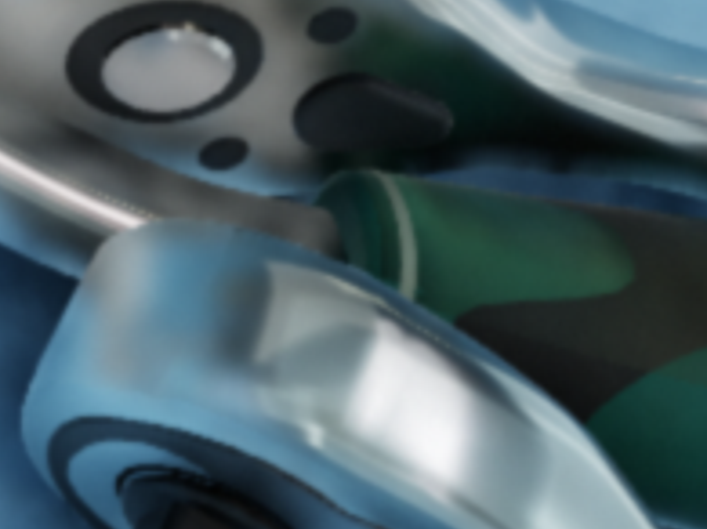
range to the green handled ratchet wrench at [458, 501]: 14.9 in
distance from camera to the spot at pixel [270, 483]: 14.8 in
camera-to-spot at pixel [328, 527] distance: 14.9 in
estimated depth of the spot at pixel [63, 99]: 15.6 in
